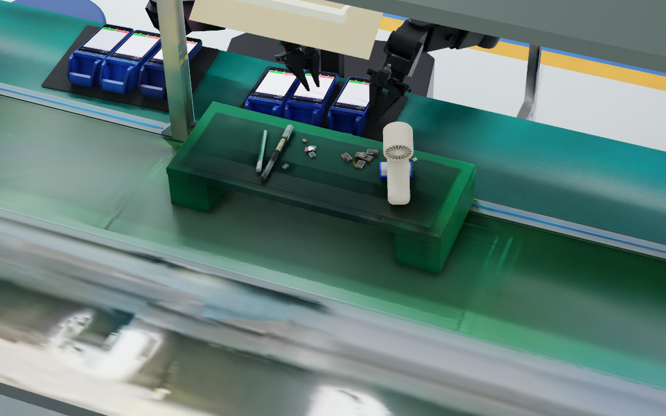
Q1. Please report the distance between the lens and pixel (660,295).
(A) 7.69 m
(B) 4.81 m
(C) 3.01 m
A1. C

Q2. Give me the depth of the handheld fan at (399,134).
(A) 9.28 m
(B) 3.05 m
(C) 1.75 m
(D) 5.32 m
A2. B

Q3. Can you tell how far the green raised shelf at (421,238) is from the camera?
(A) 6.53 m
(B) 1.39 m
(C) 14.14 m
(D) 3.02 m
A3. D

Q4. For the log: distance between the green raised shelf at (421,238) and the handheld fan at (399,134)?
(A) 0.10 m
(B) 0.47 m
(C) 0.22 m
(D) 1.01 m
A4. C

Q5. How far away does pixel (99,162) sit from the point where this was shot?
(A) 0.71 m
(B) 1.54 m
(C) 3.34 m
A5. C

Q6. Give an estimate of the distance between pixel (657,225) and pixel (204,141).
(A) 0.66 m
(B) 0.44 m
(C) 0.97 m
A6. C

